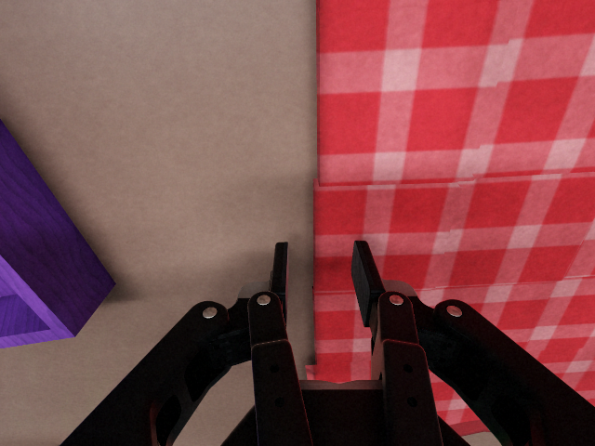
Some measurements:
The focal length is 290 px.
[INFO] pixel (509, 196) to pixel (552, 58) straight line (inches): 2.4
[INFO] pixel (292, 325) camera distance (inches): 7.9
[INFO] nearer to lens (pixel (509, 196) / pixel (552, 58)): pixel (552, 58)
